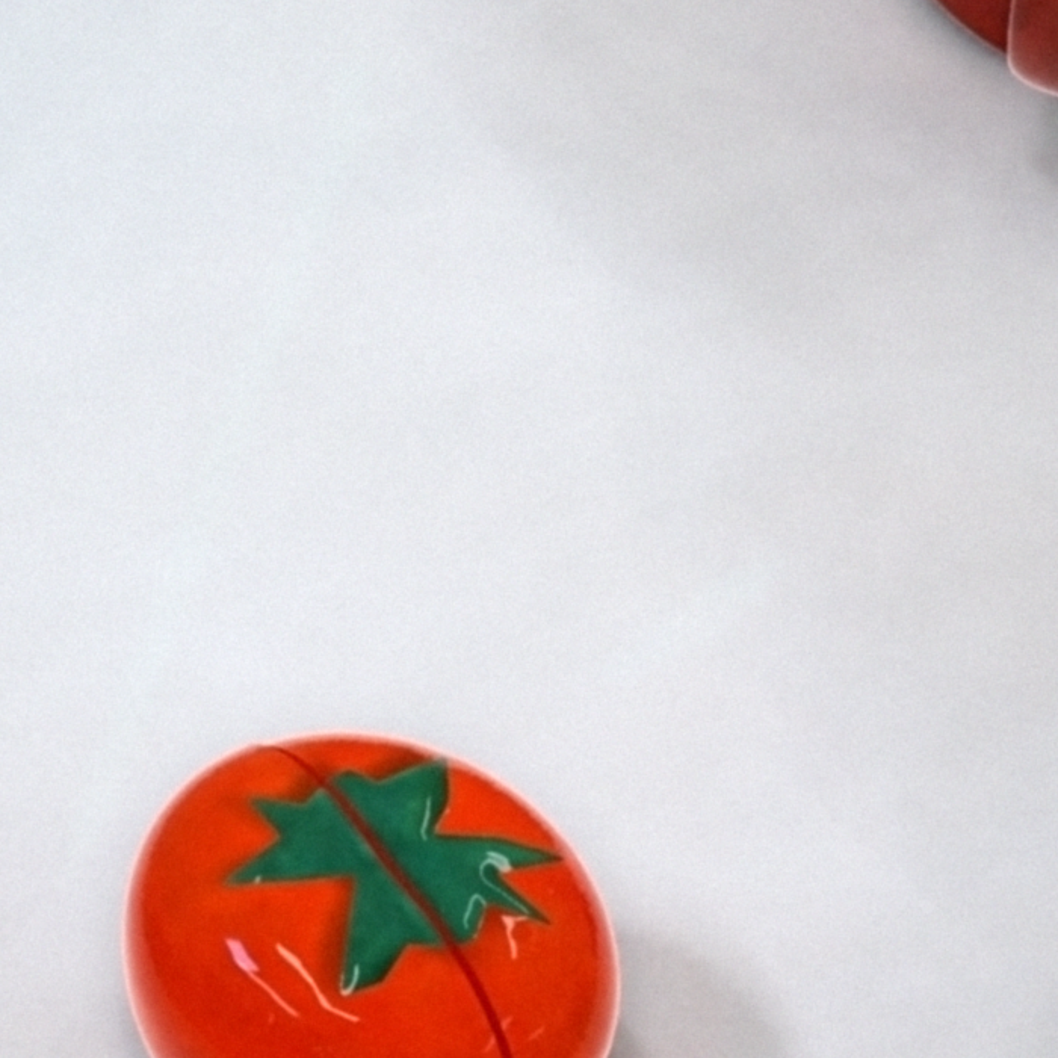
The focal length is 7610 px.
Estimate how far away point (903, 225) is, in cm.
106.8
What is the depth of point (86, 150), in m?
1.061
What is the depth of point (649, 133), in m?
1.076
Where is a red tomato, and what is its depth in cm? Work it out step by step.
Location: (395, 1014)
Endpoints: (124, 966), (617, 966)
Span in the image = 617 − 124 = 493 px
Actual span ≈ 5.9 cm
Depth = focal length × actual span ÷ span in the image = 7610 × 5.9 ÷ 493 = 91.1 cm
